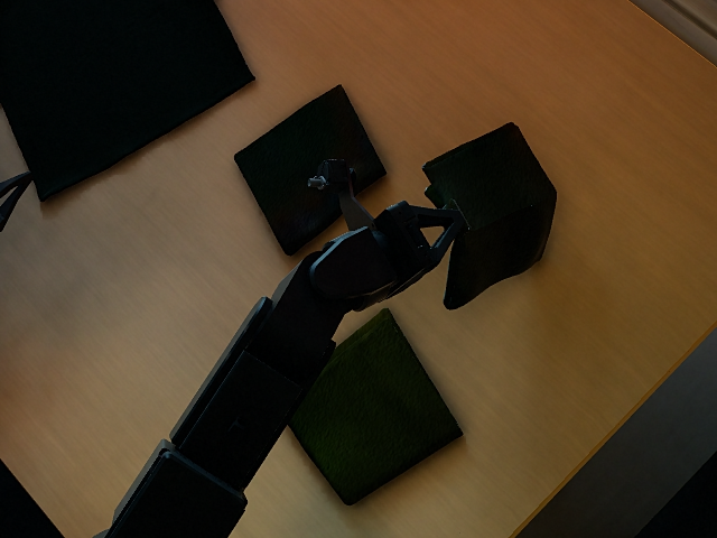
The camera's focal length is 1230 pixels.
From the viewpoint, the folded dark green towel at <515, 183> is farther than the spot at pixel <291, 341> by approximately 0.22 m.
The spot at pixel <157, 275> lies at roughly 1.48 m from the camera.
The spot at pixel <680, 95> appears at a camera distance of 1.36 m.
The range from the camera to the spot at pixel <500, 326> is 1.35 m.
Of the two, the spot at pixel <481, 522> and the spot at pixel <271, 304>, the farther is the spot at pixel <481, 522>.
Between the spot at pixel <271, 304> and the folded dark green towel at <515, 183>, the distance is 0.34 m.
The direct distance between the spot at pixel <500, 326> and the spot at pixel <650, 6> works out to 0.42 m.
